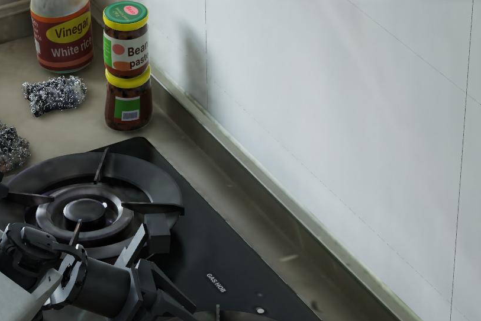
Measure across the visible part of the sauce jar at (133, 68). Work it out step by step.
Actual size ≈ 6.6 cm
Opposite edges: (105, 68), (150, 68)
Size in the image = 150 − 105 = 45 px
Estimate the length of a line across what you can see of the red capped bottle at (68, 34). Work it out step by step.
Actual size ≈ 8.9 cm
Opposite edges: (34, 37), (92, 32)
Size in the image = √((92 − 34)² + (37 − 32)²) = 58 px
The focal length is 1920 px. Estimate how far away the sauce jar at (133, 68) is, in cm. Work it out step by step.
Depth = focal length × actual size / size in the image = 1920 × 6.6 / 45 = 281.6 cm
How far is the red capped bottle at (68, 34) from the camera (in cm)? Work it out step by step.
Depth = focal length × actual size / size in the image = 1920 × 8.9 / 58 = 294.6 cm
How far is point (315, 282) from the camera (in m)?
2.48
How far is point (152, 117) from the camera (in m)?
2.83
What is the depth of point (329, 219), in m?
2.48
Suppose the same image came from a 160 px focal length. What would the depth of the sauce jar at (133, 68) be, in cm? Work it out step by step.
Depth = focal length × actual size / size in the image = 160 × 6.6 / 45 = 23.5 cm
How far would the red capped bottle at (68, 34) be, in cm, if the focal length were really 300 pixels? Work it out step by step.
Depth = focal length × actual size / size in the image = 300 × 8.9 / 58 = 46.0 cm
